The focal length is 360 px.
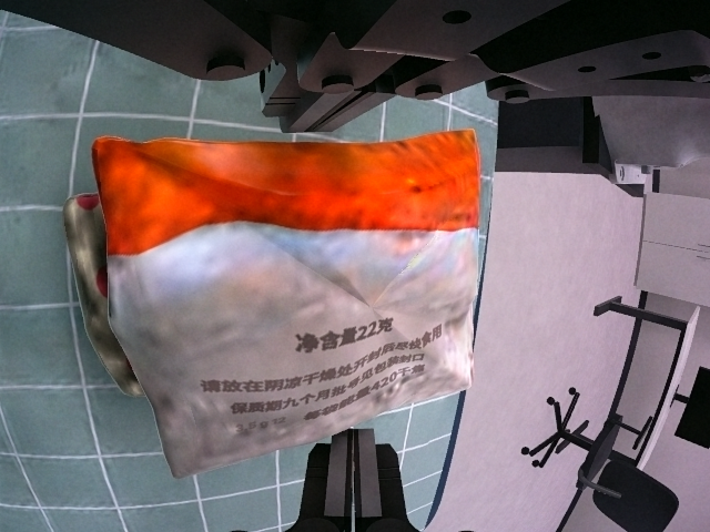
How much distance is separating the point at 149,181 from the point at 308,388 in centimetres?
6.3

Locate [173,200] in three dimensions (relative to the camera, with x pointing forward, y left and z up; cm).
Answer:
(7.3, 4.0, 1.5)

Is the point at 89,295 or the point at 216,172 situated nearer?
the point at 216,172

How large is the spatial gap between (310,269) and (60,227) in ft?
0.353

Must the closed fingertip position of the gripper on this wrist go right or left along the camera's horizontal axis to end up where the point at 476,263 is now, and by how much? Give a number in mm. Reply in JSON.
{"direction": "right", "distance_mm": 40}

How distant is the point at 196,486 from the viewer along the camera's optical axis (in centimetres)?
15.6

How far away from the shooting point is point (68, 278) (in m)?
0.113

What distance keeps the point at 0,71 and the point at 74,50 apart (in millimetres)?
35

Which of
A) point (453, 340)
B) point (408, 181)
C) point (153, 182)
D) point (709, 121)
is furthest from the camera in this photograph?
point (709, 121)

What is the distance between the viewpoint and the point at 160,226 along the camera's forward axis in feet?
0.232

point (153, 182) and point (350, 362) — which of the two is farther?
point (350, 362)

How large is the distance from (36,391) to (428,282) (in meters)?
0.169

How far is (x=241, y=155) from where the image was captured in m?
0.079

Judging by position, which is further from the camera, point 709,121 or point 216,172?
point 709,121

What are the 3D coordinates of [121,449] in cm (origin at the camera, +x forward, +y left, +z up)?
(13.3, 11.2, -8.8)

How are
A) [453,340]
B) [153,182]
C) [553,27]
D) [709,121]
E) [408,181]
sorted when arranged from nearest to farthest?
[553,27] → [153,182] → [408,181] → [453,340] → [709,121]

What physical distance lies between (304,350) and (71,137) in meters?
0.122

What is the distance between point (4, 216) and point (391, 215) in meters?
0.145

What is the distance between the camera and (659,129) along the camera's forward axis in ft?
0.796

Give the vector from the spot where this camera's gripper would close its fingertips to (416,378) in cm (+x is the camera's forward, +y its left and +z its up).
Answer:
(0.6, -2.1, 2.7)

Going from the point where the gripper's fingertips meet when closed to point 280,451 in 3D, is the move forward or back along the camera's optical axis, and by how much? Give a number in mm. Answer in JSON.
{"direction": "forward", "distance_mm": 71}

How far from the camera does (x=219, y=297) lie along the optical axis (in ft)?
0.250

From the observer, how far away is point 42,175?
10.0 centimetres

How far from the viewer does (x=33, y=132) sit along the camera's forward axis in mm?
95

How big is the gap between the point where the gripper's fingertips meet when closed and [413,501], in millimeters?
200

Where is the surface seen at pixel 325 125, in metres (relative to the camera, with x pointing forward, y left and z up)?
(0.086, 0.007, 0.035)

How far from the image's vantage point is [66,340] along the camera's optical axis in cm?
11.6
